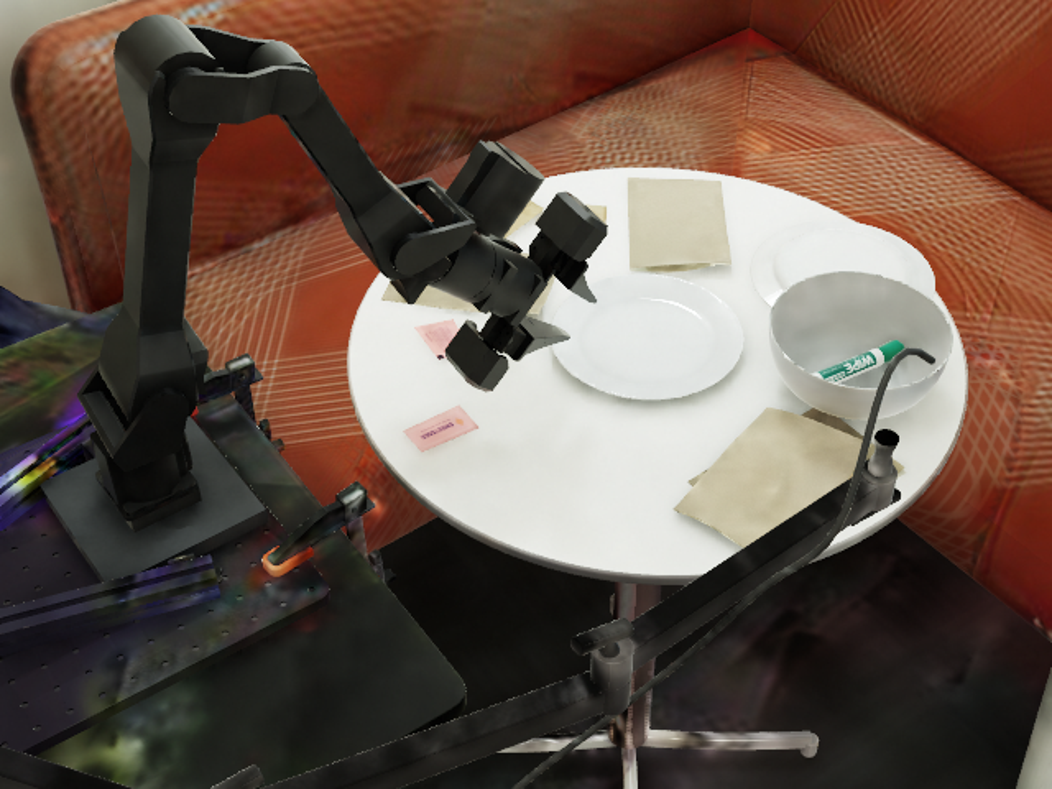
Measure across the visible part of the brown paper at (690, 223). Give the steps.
True size ~ 10.6 cm
Opposite edges: (628, 225), (726, 223)
Size in the image = sqrt((726 - 628)**2 + (225 - 223)**2) = 98 px
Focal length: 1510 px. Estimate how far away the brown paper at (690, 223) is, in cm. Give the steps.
Distance from the camera = focal length * true size / size in the image = 1510 * 10.6 / 98 = 163.3 cm
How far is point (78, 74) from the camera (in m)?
1.82
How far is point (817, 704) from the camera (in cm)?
202.9
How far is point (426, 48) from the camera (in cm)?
208.6
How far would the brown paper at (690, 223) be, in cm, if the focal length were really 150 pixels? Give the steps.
Distance from the camera = focal length * true size / size in the image = 150 * 10.6 / 98 = 16.2 cm
